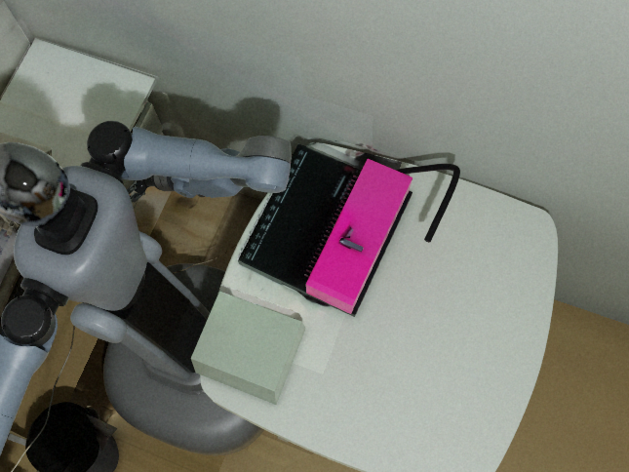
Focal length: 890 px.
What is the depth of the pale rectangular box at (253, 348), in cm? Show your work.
Physical size ≈ 23.7 cm
Endpoints: (202, 328), (292, 364)
Apparent size = √((292 − 202)² + (364 − 328)²) = 97 px
Depth = focal length × physical size / apparent size = 890 × 23.7 / 97 = 217.5 cm
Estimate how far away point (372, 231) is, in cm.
219.6
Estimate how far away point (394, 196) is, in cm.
222.3
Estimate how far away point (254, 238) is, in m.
2.311
